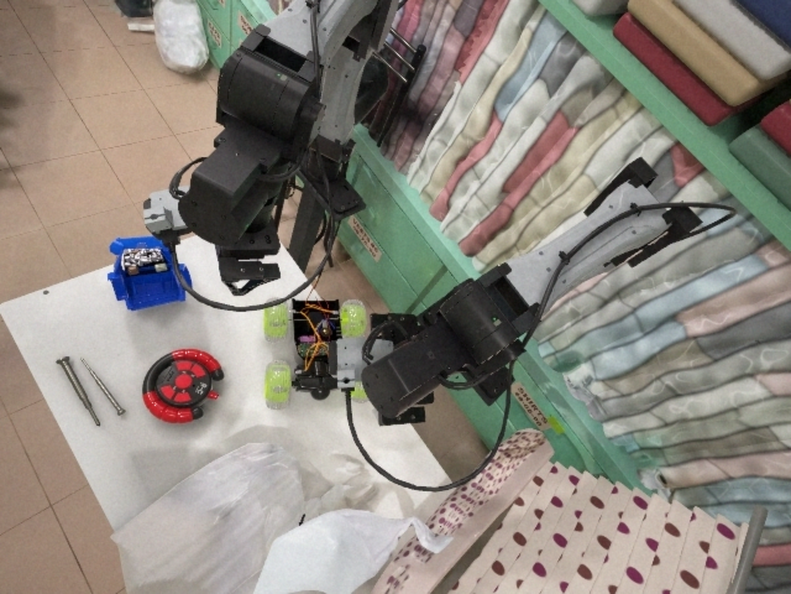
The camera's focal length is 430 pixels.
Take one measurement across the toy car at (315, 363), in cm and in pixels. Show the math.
Physical size ≈ 16.3 cm
Edge pixels: (314, 300), (316, 400)
Size in pixels = √((316 - 314)² + (400 - 300)²) = 100 px
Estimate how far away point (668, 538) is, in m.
0.48
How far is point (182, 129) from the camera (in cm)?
203.3
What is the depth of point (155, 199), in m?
0.46
